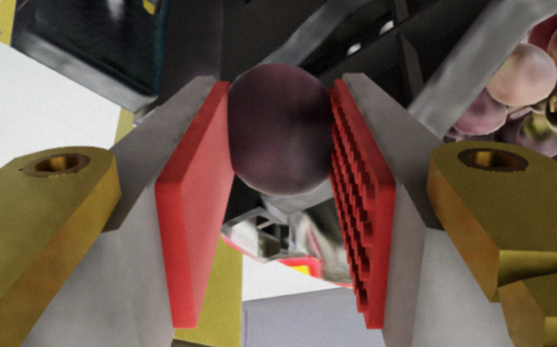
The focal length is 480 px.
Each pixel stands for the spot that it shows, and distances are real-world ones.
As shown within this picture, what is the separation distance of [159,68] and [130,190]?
0.158m

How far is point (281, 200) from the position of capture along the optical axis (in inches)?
6.89

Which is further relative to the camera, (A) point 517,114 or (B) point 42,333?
(A) point 517,114

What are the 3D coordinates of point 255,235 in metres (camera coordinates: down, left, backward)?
(0.027, 0.010, -0.207)

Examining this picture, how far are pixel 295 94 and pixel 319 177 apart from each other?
0.019 meters

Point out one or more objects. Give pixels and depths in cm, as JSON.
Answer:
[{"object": "loose grape", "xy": [287, 147], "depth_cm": 9.6}]

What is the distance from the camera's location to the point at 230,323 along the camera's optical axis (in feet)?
1.754

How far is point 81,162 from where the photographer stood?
0.046 meters

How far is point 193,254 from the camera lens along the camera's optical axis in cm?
6.2

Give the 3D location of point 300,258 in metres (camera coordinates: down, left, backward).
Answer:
(0.037, -0.010, -0.209)

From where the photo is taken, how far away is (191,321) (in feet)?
0.205

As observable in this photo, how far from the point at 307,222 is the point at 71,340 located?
0.564ft

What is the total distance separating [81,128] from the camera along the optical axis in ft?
4.862

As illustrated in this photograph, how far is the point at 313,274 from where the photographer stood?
0.224m

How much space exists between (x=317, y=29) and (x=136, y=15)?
7.9 centimetres

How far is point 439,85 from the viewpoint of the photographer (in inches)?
5.54

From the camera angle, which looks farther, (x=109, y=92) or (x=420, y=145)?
(x=109, y=92)

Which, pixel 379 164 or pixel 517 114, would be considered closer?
pixel 379 164
